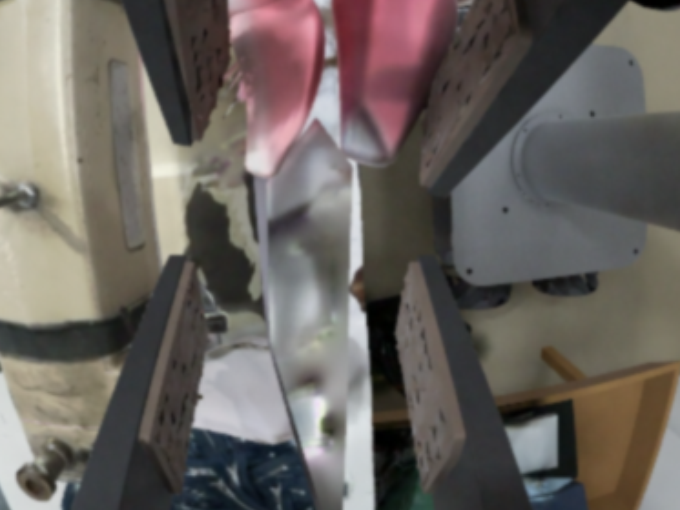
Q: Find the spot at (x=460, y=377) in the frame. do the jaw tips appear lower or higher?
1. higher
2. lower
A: 1. higher
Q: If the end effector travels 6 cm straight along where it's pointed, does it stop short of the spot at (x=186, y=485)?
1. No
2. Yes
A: 2. Yes
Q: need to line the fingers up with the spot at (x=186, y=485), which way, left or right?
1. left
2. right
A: 1. left
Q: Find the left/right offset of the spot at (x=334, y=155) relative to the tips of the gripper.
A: right: 0.7 cm
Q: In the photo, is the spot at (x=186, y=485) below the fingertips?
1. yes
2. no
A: 1. yes
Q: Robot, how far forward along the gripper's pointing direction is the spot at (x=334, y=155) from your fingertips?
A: 1.4 cm
